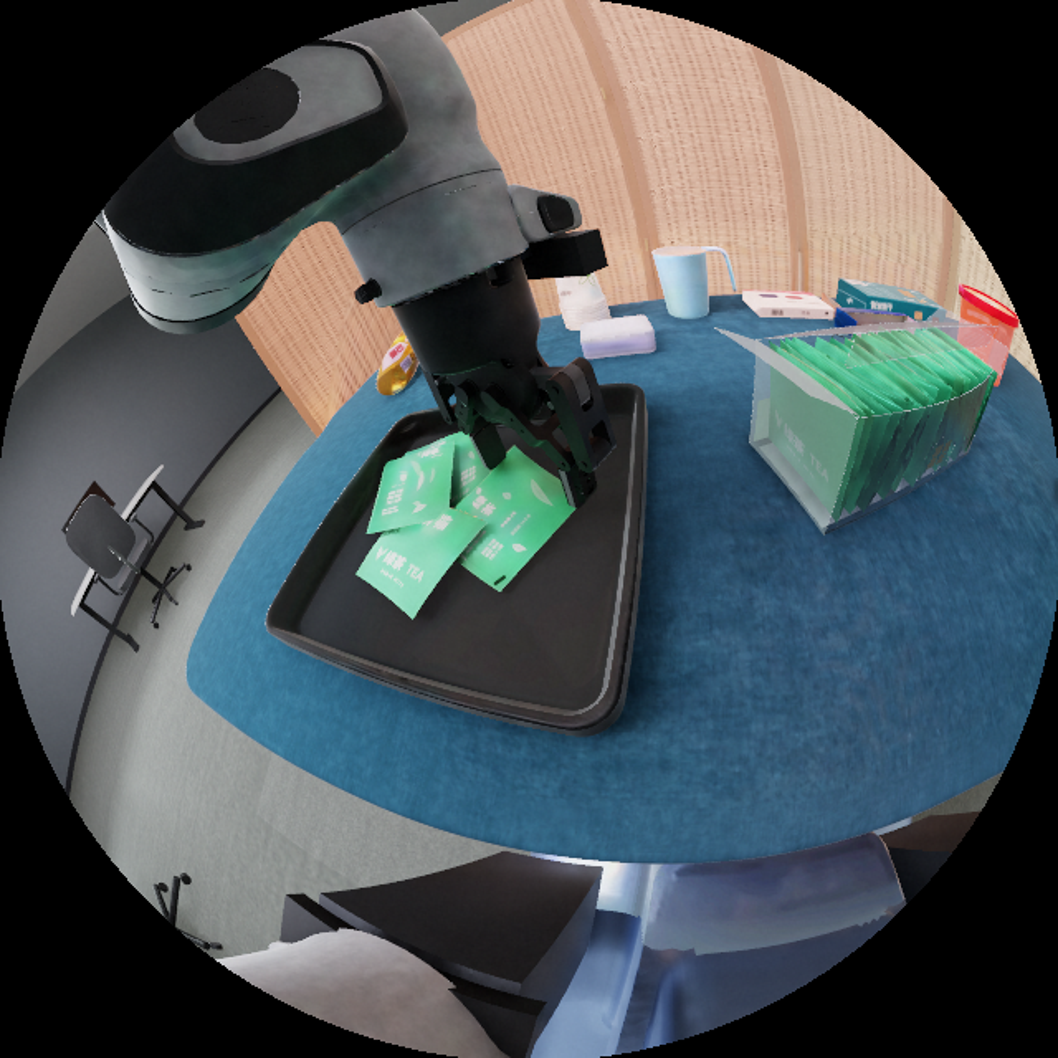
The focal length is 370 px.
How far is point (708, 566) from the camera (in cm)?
20.5
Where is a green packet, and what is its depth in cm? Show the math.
Pixel: (526, 506)
Opposite edges: (462, 565), (547, 472)
Apparent size = √((547 - 462)² + (565 - 472)²) = 126 px
True size ≈ 9.9 cm
Distance from the camera = focal length · true size / apparent size = 370 · 9.9 / 126 = 29.1 cm
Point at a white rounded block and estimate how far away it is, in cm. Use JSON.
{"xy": [627, 336], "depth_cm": 37.6}
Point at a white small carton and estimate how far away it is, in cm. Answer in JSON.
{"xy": [815, 311], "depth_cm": 35.1}
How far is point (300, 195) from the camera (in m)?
0.065
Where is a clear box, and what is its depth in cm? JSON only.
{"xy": [840, 447], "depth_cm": 14.5}
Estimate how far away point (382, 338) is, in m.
0.736
